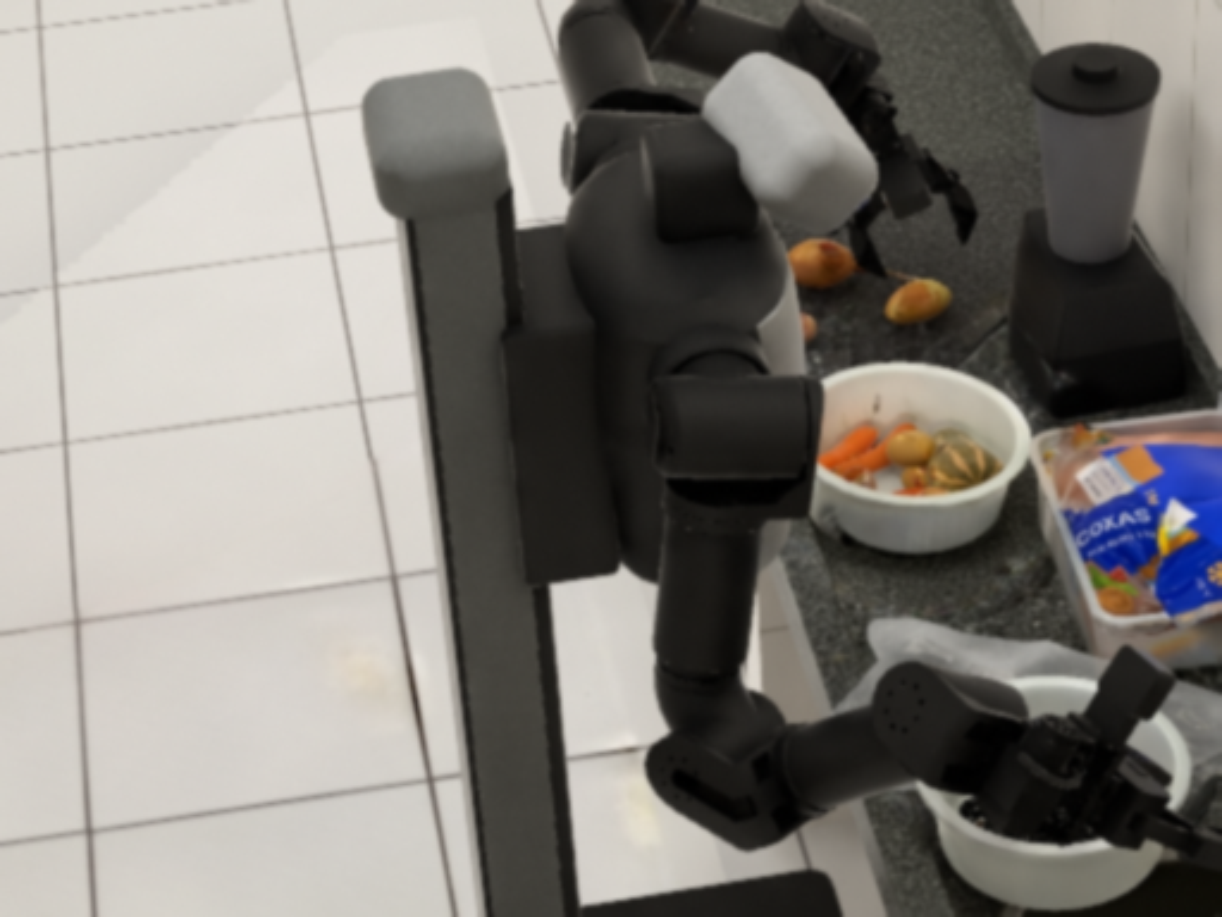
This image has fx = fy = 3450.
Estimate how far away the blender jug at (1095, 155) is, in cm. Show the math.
True span ≈ 23.7 cm
Edges: (1095, 42), (1095, 262)
Span in pixels = 262 - 42 = 220 px
Distance = focal length * true span / span in pixels = 3450 * 23.7 / 220 = 371.7 cm
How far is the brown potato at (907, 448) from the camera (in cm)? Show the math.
True span ≈ 5.3 cm
Edges: (886, 448), (934, 448)
Span in pixels = 934 - 886 = 48 px
Distance = focal length * true span / span in pixels = 3450 * 5.3 / 48 = 380.9 cm
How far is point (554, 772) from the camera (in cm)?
330.6
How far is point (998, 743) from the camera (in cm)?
279.4
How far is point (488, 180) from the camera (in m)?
2.911
